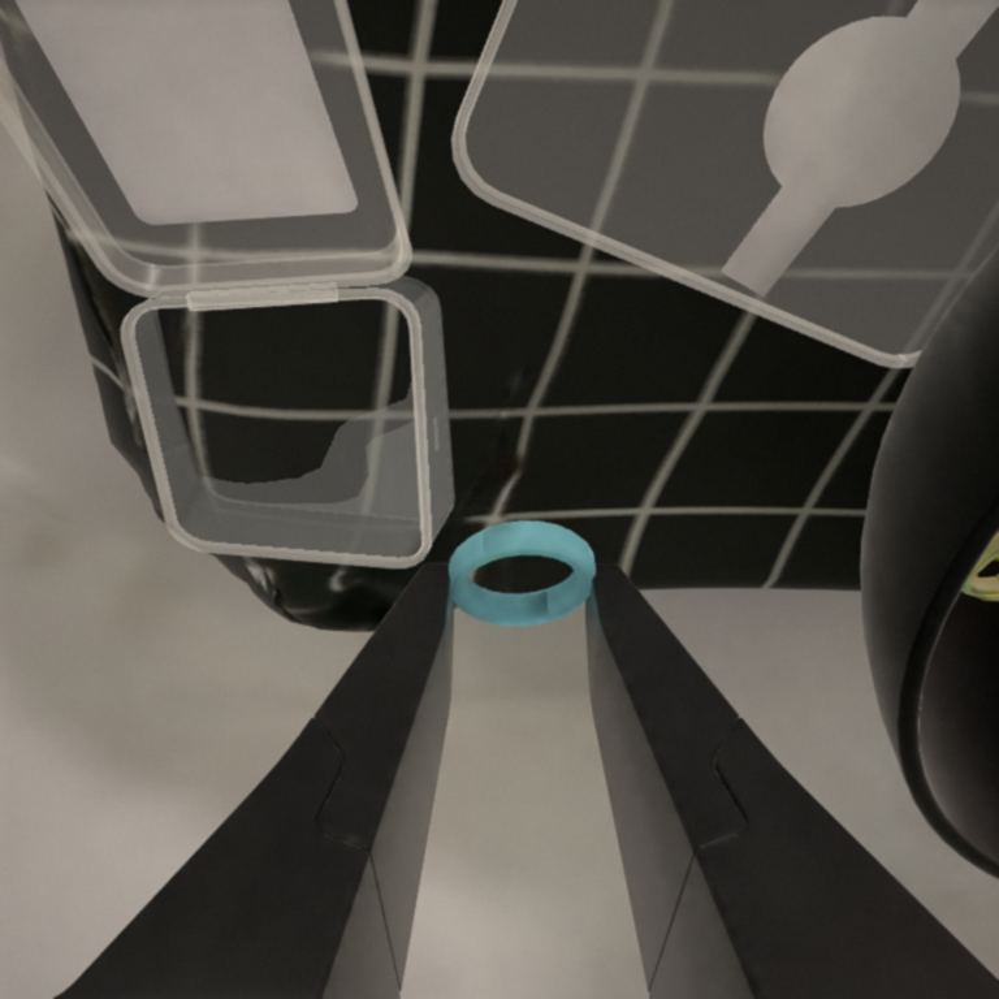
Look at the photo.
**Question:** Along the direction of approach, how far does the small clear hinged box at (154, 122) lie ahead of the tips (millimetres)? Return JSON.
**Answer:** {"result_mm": 50}

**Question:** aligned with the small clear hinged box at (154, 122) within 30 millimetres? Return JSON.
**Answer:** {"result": false}

